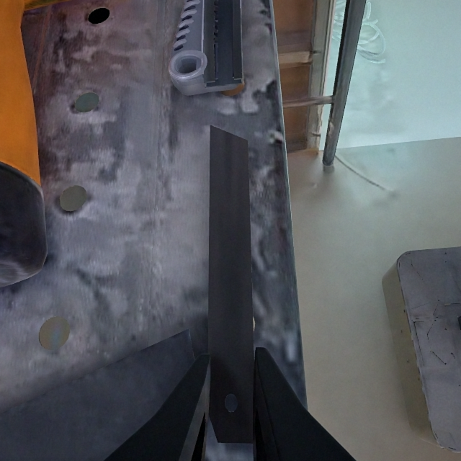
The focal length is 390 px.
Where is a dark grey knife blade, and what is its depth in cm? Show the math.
Position in the image: (229, 169)
Edge pixels: (231, 133), (231, 442)
Span in pixels = 442 - 133 = 309 px
Actual span ≈ 9.8 cm
Depth = focal length · actual span / span in pixels = 390 · 9.8 / 309 = 12.4 cm
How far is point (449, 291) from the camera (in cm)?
104.2
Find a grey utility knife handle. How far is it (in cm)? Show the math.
Position in the image: (202, 35)
Edge pixels: (172, 48), (241, 46)
Span in pixels = √((241 - 172)² + (48 - 46)²) = 69 px
Actual span ≈ 3.1 cm
Depth = focal length · actual span / span in pixels = 390 · 3.1 / 69 = 17.5 cm
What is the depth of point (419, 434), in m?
1.042
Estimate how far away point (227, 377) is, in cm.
11.2
